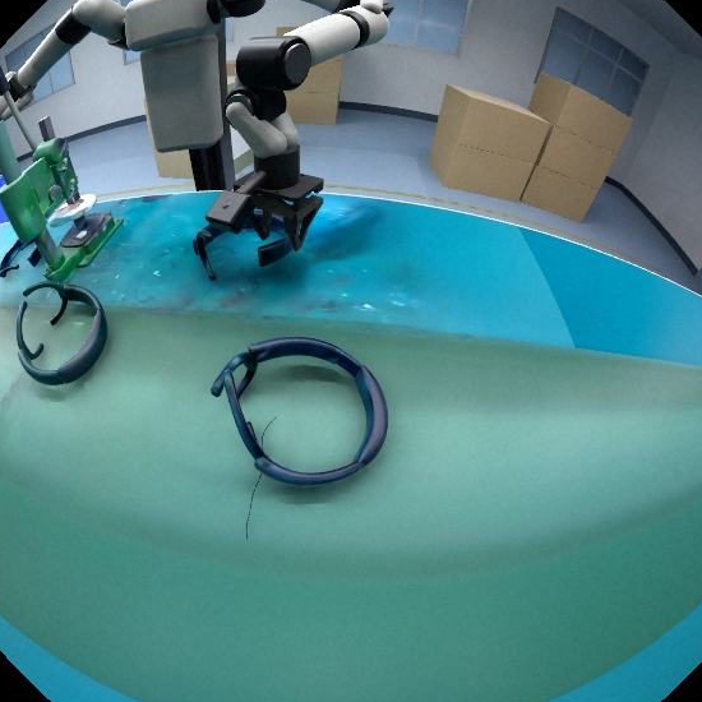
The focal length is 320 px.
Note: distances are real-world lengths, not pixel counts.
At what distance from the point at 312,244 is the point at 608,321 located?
58.7cm

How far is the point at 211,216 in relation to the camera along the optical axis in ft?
0.973

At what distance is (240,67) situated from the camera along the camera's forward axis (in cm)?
22.0

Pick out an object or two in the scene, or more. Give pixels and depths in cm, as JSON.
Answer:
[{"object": "dark blue open ring", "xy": [368, 387], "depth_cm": 33.6}, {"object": "green hand press", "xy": [37, 195], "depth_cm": 31.1}]

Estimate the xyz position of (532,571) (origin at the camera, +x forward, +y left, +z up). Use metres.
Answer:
(0.255, -0.199, -0.243)

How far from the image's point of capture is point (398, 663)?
0.658 feet

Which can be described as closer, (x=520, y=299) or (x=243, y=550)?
(x=243, y=550)

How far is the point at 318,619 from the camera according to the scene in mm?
225

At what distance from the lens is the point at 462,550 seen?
0.272 m

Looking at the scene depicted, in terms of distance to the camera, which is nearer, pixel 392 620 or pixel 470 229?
pixel 392 620

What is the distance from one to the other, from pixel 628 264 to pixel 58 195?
1.351m

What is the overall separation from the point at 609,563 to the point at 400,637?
28.4 cm

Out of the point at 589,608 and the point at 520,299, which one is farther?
the point at 520,299

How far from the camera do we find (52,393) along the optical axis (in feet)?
1.026

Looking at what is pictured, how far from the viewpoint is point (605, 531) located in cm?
27.5

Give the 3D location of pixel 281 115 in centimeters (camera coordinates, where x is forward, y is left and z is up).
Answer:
(29.6, 8.2, 27.2)

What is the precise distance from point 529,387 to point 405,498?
23.2cm

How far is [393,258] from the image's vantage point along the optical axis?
0.508 meters
